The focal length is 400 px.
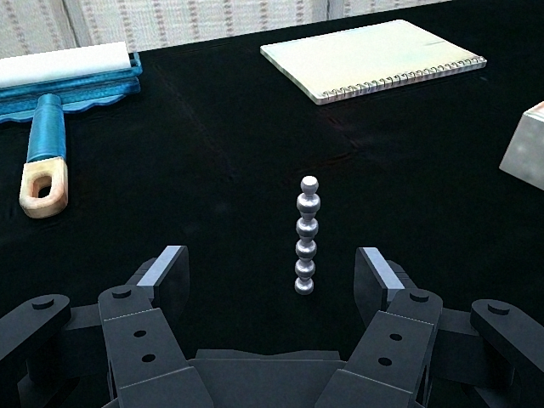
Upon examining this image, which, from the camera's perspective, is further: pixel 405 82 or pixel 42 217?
pixel 405 82

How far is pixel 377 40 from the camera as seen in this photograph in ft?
1.601

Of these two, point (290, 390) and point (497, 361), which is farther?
point (497, 361)

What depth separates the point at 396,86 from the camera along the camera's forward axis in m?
0.409

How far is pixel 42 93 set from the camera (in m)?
0.373

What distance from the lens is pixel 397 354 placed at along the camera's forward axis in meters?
0.075

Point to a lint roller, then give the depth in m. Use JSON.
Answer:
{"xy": [101, 69], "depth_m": 0.388}

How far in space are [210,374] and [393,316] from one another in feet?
0.136

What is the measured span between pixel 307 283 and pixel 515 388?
0.127 metres

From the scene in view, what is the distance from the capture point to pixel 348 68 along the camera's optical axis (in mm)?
429

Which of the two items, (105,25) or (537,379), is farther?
(105,25)

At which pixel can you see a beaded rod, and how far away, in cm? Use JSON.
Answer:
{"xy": [310, 201], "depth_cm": 17.8}

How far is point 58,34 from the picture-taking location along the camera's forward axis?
791 mm

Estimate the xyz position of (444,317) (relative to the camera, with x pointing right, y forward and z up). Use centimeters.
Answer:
(4.7, 10.7, -3.1)

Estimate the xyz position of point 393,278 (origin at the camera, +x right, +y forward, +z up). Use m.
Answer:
(0.037, 0.121, -0.023)

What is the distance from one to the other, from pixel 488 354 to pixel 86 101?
1.284 ft

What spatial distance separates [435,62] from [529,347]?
0.415m

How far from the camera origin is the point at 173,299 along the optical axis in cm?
13.2

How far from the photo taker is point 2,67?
36.8 cm
